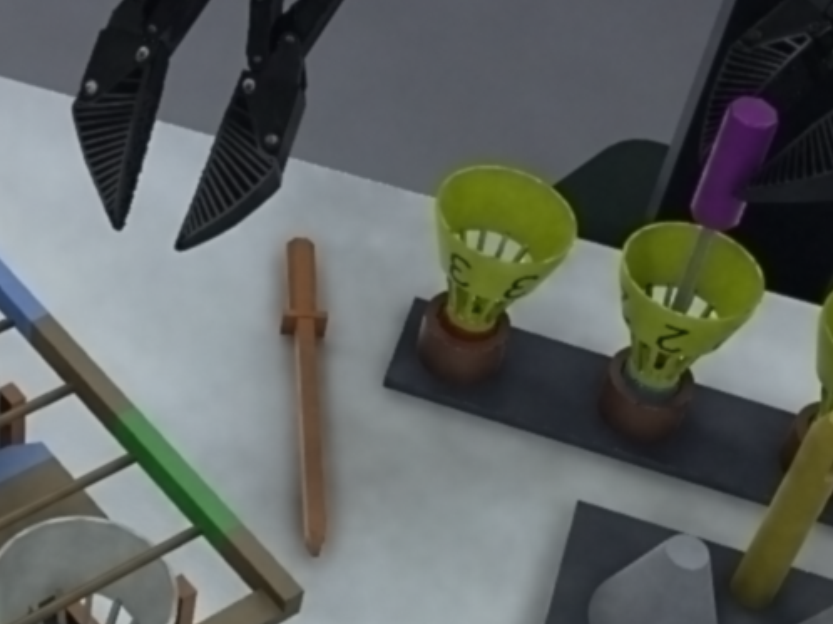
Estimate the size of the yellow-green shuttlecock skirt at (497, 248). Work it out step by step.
Physical size ≈ 6.4 cm
Edge pixels: (441, 184), (533, 289)
Size in the image = √((533 - 441)² + (289 - 184)²) = 140 px
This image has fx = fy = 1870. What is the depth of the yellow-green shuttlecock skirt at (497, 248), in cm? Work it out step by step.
Depth = focal length · physical size / size in the image = 1870 · 6.4 / 140 = 85.5 cm
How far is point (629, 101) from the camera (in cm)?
233.7
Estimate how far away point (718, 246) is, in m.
0.866
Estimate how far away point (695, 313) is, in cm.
97.2
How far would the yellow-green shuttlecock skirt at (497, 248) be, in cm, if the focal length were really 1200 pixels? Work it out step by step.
Depth = focal length · physical size / size in the image = 1200 · 6.4 / 140 = 54.9 cm
